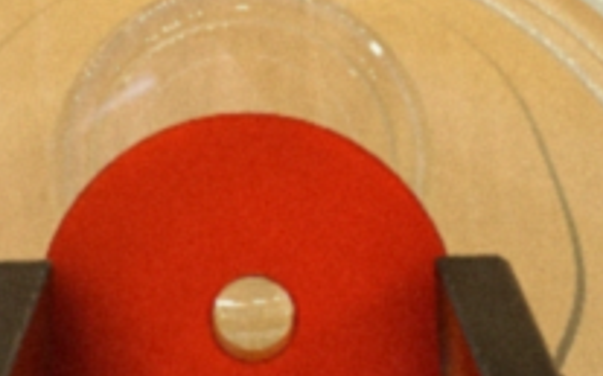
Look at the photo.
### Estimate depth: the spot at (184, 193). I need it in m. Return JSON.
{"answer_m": 0.150}

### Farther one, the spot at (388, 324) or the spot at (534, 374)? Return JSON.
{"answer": "spot at (388, 324)"}

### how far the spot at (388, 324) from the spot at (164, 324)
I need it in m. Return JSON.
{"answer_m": 0.019}

